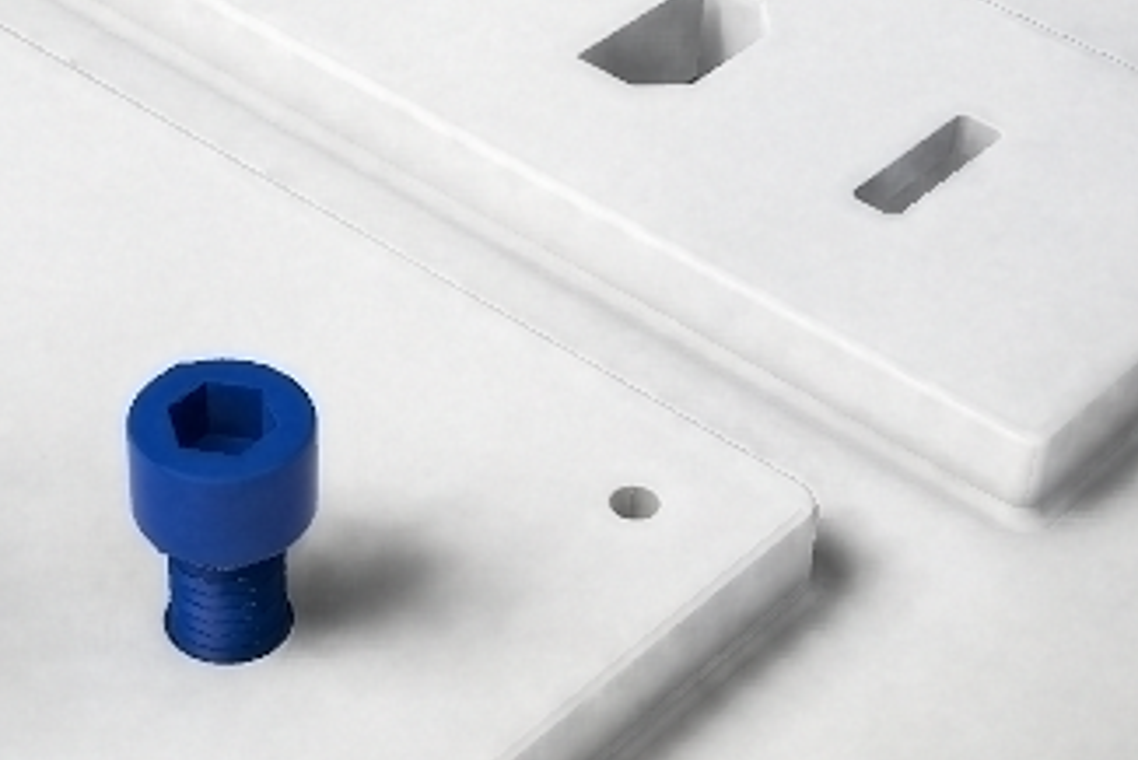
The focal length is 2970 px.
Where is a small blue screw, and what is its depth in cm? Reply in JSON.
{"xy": [222, 481], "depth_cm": 19.2}
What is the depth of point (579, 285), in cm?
25.1
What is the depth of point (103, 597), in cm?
21.0
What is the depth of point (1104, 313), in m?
0.237
